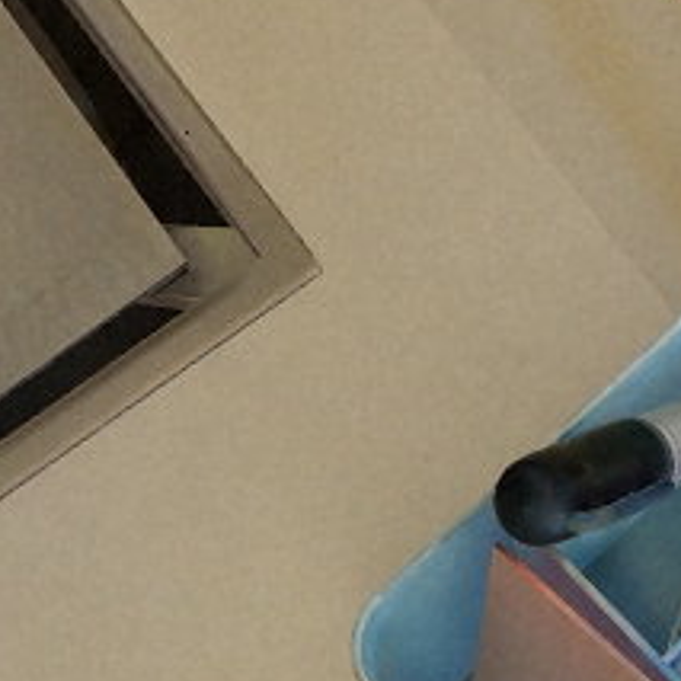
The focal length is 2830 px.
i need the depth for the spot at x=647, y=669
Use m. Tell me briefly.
0.553m or so.
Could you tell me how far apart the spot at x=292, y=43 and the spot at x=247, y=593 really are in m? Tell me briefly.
Close to 0.138m.
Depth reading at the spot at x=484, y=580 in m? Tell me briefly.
0.590m, roughly.
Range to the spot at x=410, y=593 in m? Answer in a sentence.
Its depth is about 0.559m.
